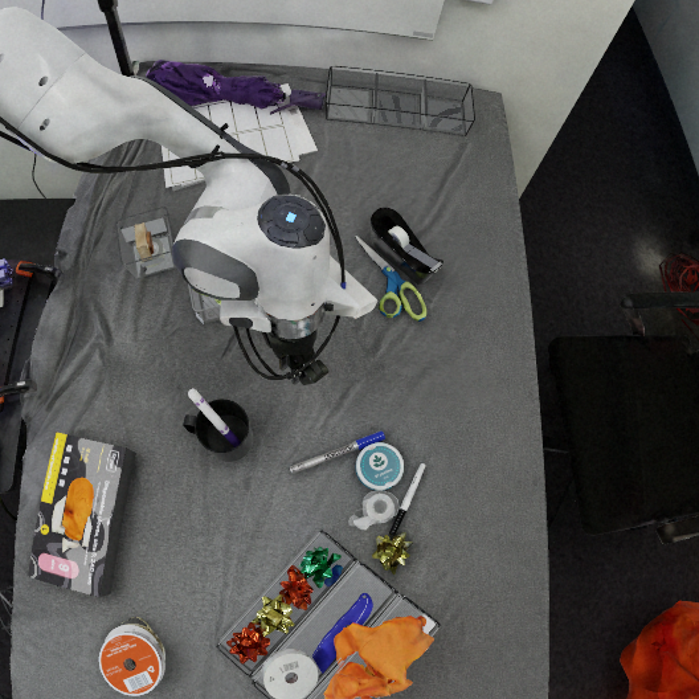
| camera-to-chair at column 622, row 441 distance (inches) | 49 |
| distance from camera to the dark grey box at column 60, row 555 (inches) | 31 |
| measured depth of the empty clear divided tray at column 413, row 105 (inches) | 48 |
| camera range to the surface at column 82, row 148 (inches) | 20 |
| closer to viewer the surface at column 217, row 502 vs the surface at column 658, row 456 | surface at column 217, row 502 |
| farther target (the surface at column 29, row 81, the surface at column 350, row 392) | surface at column 350, row 392 |
| the surface at column 536, row 60 z-depth (inches) | 46 |
| depth of the surface at column 196, row 115 (inches) | 23 |
